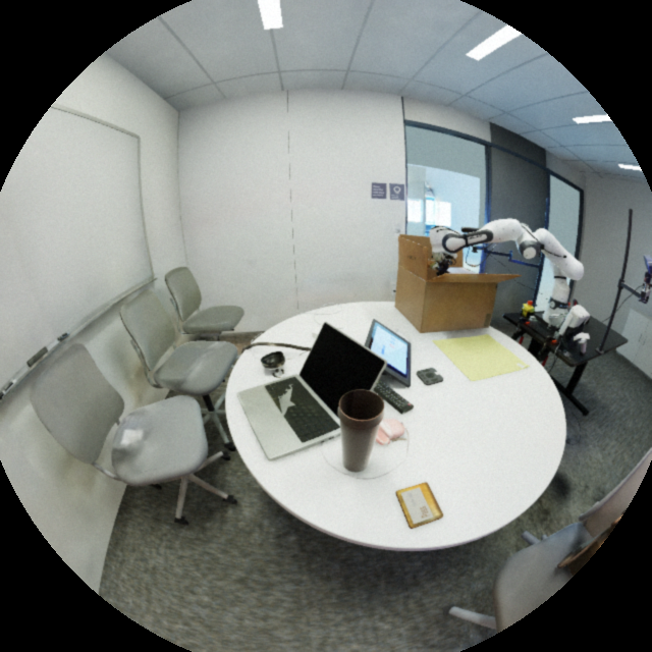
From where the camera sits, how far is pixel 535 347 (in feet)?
3.338

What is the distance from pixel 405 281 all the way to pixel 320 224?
4.708 feet

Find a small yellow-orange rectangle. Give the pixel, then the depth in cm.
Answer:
[415,501], 40.6 cm

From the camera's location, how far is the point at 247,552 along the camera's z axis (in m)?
0.734

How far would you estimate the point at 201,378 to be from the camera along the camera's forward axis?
1115 mm

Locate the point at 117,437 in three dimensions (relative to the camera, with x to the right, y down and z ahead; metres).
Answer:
(-0.947, 0.507, 0.732)

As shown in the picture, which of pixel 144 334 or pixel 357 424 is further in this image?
pixel 144 334

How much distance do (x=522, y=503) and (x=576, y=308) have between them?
977 millimetres

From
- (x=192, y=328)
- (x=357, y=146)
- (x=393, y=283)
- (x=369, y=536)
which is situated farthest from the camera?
(x=393, y=283)

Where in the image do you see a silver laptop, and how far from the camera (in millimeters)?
(299,406), 697 millimeters

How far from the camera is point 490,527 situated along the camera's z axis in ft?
1.006

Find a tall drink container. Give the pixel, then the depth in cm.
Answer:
(351, 415), 50.1 cm

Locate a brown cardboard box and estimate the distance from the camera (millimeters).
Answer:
[473,296], 1059 millimeters

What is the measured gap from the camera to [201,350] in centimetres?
135.6

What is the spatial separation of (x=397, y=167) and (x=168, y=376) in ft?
8.854

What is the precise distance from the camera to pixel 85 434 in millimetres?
559

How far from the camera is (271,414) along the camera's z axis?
2.201 ft

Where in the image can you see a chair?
[150, 335]

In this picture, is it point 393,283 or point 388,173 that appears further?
point 393,283

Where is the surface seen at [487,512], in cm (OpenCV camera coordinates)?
(36.0, 41.7, 34.1)

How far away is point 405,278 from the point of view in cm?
123.1

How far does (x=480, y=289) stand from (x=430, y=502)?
102.3 centimetres
